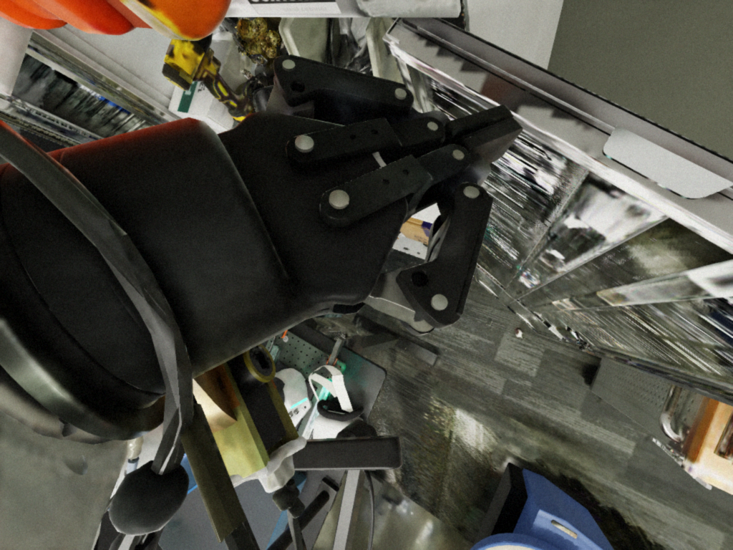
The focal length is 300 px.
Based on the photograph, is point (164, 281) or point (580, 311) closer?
point (164, 281)

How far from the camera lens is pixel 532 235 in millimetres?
367

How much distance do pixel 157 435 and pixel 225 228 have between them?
67.2 centimetres

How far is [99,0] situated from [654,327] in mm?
597

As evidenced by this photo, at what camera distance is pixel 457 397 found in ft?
5.887

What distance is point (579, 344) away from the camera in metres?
0.678

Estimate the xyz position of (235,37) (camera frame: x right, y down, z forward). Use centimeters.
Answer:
(-27.8, -50.5, 63.2)

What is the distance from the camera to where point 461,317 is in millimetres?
1842

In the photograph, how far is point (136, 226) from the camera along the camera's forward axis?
6.3cm

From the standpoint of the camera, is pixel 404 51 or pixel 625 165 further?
pixel 404 51

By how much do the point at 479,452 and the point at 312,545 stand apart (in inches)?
45.67

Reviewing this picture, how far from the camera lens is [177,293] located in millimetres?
67

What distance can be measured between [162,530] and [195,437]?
1612 millimetres

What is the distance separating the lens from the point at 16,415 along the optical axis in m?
0.057

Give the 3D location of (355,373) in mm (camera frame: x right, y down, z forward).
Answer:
(-35, 309, 932)

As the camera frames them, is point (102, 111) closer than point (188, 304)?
No

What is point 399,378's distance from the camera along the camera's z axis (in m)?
1.938
